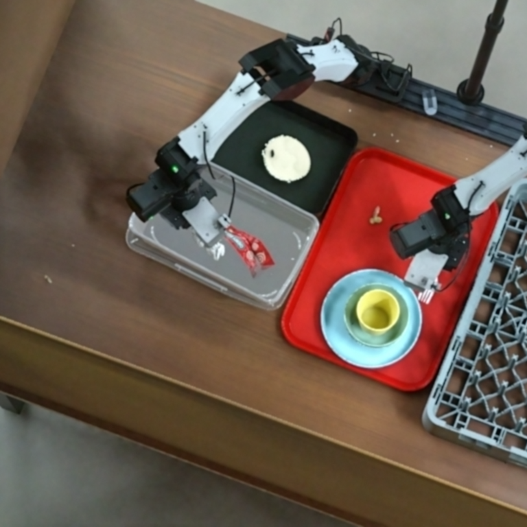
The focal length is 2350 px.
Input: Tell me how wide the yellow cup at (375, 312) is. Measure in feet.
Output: 0.3 feet
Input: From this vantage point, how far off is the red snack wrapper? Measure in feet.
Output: 14.3 feet
